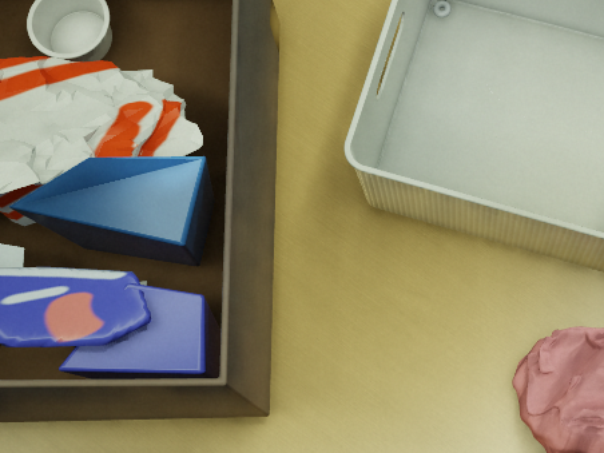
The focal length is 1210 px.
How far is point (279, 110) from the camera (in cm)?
139.4
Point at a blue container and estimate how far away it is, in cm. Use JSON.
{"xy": [80, 207], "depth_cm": 110.8}
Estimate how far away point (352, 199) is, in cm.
136.2
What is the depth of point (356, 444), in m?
1.284
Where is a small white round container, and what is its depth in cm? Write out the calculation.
Location: (59, 14)
Opposite edges: (26, 22), (109, 22)
Size in pixels = 109 − 26 = 83 px
Physical size ≈ 8.8 cm
Depth = focal length × physical size / size in pixels = 1210 × 8.8 / 83 = 128.3 cm
